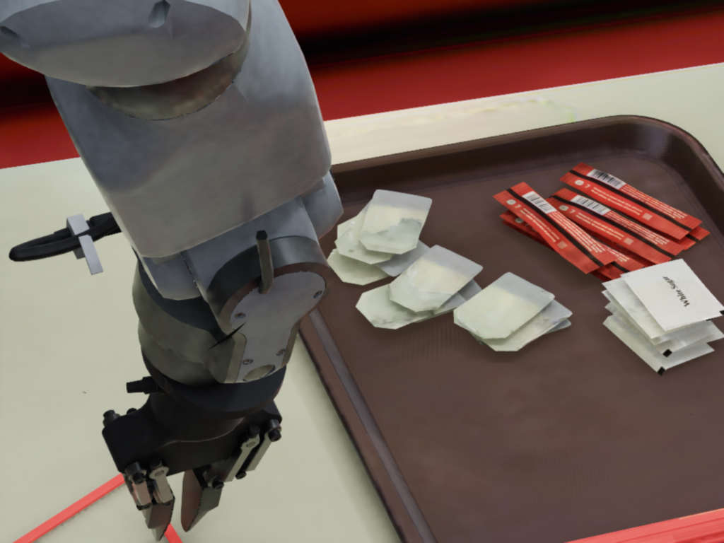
[request] I need to know which of the point at 266,432 and the coffee stick at 556,226 is farther from the camera.
[reply] That would be the coffee stick at 556,226.
[request] Camera distance of the sugar sachet at 652,283 in m?
[reply] 1.71 metres from the camera.
[request] what is distance between the tea bag at 400,231 and the sugar sachet at 652,283
In m, please.
[reply] Estimated: 0.16 metres.
[request] Can you measure the red stirrer at 654,532 to the coffee stick at 556,226 in m?
[reply] About 0.26 metres, straight-line.
[request] I need to know: is the point at 280,269 nearer the camera than the point at 719,341 is? Return a boolean.
[reply] true
